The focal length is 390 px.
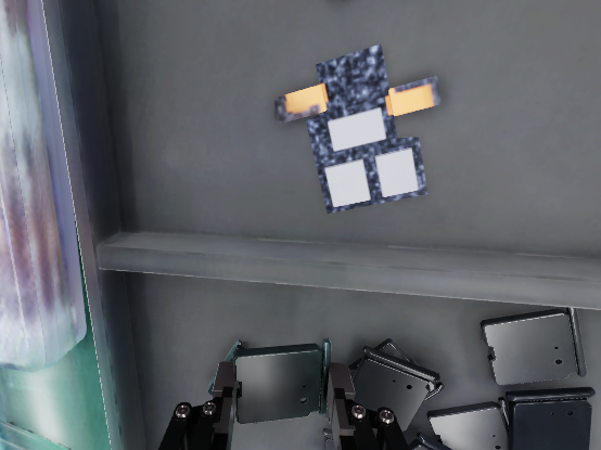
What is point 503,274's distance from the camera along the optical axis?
176 mm

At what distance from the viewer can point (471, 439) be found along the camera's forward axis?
8.93 inches

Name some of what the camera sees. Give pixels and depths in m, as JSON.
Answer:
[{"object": "notched square plate", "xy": [515, 359], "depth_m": 0.208}, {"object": "circuit board", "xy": [370, 165], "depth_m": 0.190}, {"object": "grey square plate", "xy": [282, 373], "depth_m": 0.163}]

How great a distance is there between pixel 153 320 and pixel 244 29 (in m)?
0.175

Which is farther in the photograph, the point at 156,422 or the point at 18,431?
the point at 18,431

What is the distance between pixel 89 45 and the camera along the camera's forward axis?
18.1cm

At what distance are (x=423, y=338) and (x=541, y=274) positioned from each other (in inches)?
2.66

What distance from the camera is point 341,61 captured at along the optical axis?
17.7 cm

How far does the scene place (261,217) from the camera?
206mm

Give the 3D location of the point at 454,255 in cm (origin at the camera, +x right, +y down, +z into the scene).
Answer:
(7.2, 1.5, 19.4)

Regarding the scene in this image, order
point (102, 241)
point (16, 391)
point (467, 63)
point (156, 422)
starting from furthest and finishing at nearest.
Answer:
point (16, 391), point (156, 422), point (102, 241), point (467, 63)

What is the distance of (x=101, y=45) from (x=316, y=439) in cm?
26.0

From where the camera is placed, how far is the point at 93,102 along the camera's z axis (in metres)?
0.188

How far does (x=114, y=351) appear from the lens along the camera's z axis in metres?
0.223

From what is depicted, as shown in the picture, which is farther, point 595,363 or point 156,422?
point 156,422

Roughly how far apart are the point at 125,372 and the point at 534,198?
0.246 m

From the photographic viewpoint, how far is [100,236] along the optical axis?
201 mm

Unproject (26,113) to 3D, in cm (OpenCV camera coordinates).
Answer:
(-13.9, -5.7, 18.4)
